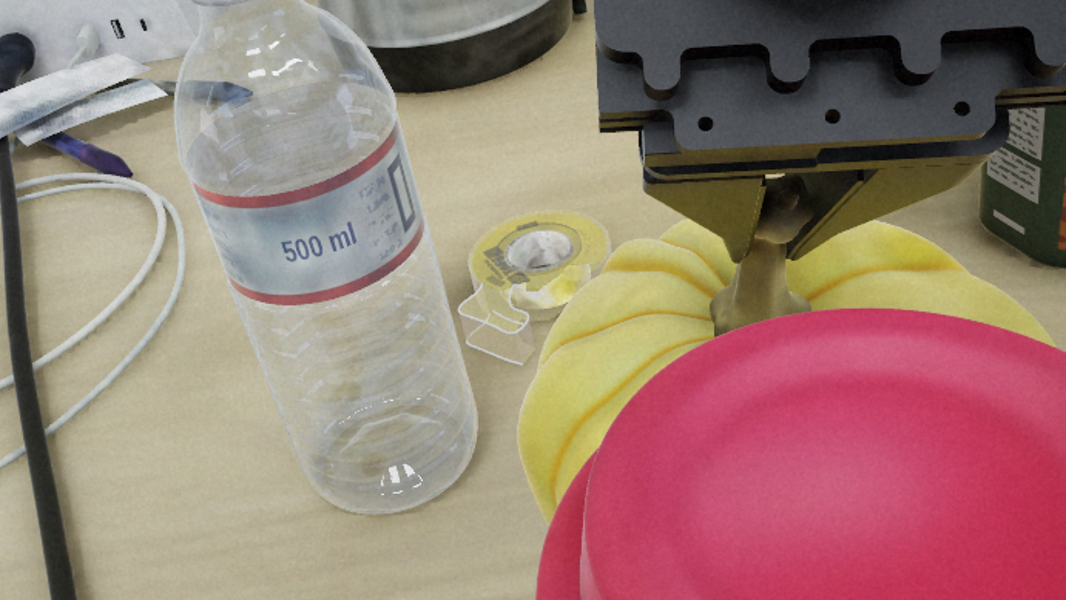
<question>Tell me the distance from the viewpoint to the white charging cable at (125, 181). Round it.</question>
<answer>Roughly 0.64 m</answer>
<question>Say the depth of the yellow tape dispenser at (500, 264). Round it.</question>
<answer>Roughly 0.50 m</answer>
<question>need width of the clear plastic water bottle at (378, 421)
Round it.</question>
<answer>Roughly 0.06 m</answer>
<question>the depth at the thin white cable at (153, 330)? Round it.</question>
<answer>Roughly 0.54 m</answer>
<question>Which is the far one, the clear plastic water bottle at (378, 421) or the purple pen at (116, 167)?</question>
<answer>The purple pen</answer>
